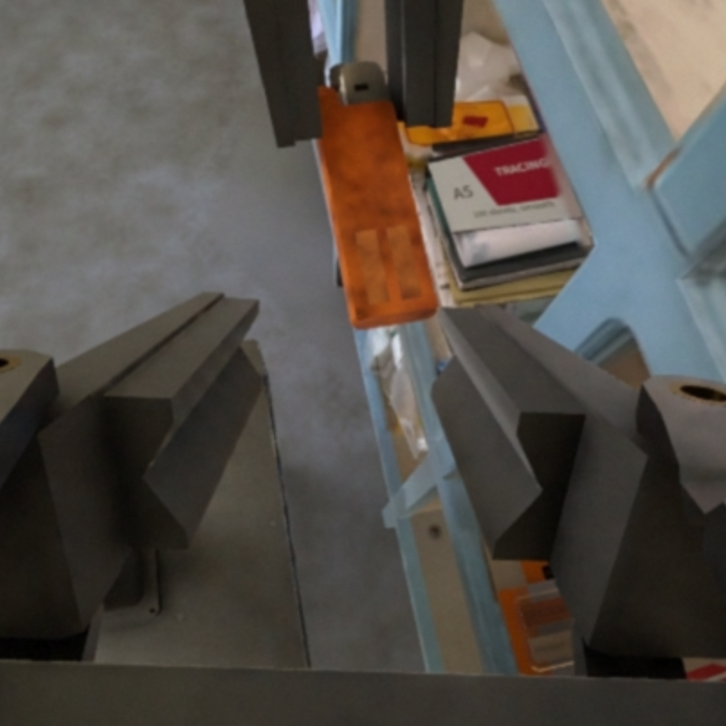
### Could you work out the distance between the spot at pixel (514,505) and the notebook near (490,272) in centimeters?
Around 54.2 cm, point to point.

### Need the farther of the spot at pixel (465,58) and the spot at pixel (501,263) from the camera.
The spot at pixel (465,58), by depth.

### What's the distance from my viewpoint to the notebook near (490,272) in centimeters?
57.5 cm.

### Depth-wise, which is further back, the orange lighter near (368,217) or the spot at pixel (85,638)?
The orange lighter near (368,217) is the farther one.

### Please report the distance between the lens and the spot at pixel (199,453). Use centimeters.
It's 7.2 cm away.

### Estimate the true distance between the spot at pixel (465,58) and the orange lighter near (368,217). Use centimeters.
I get 73.8 cm.

